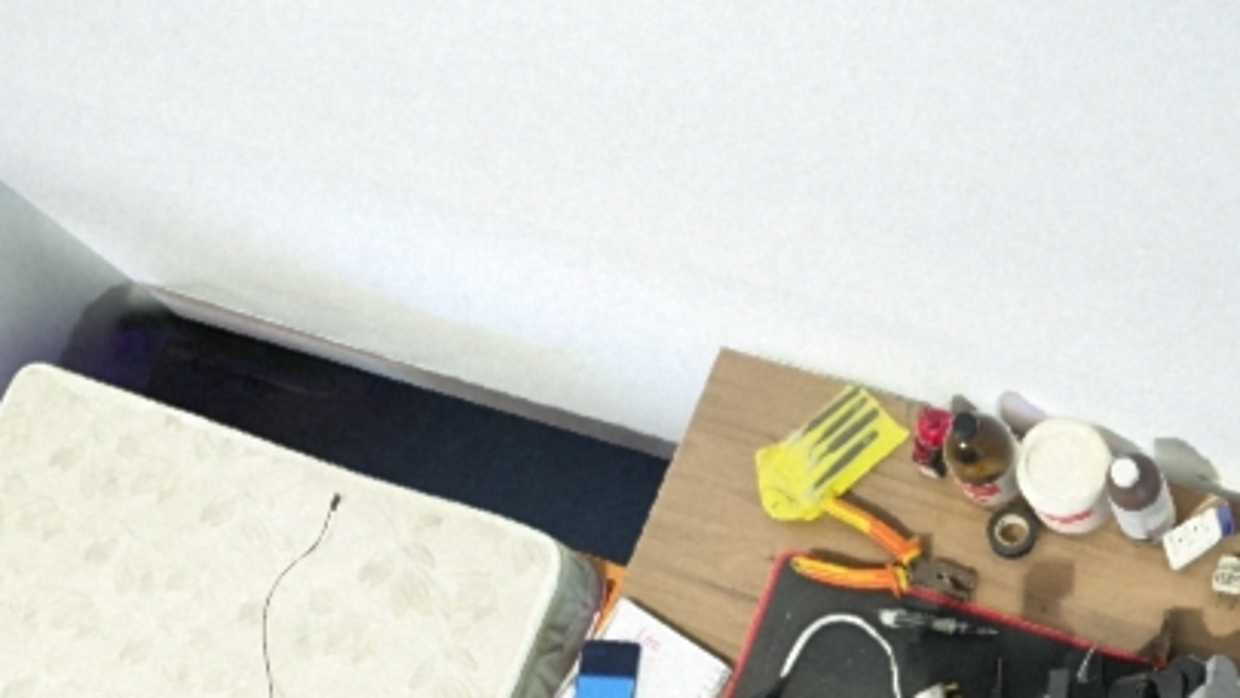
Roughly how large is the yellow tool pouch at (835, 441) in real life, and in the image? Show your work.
Actual span ≈ 18.7 cm
Endpoints: (763, 508), (878, 402)
Span in pixels = √((878 - 763)² + (508 - 402)²) = 156 px
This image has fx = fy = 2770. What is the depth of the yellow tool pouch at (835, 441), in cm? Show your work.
Depth = focal length · actual span / span in pixels = 2770 · 18.7 / 156 = 332.0 cm
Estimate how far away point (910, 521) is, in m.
3.277
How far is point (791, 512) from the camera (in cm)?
330.8
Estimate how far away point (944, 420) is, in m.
3.232
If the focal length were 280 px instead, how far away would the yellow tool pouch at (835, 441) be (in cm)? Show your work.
Depth = focal length · actual span / span in pixels = 280 · 18.7 / 156 = 33.6 cm
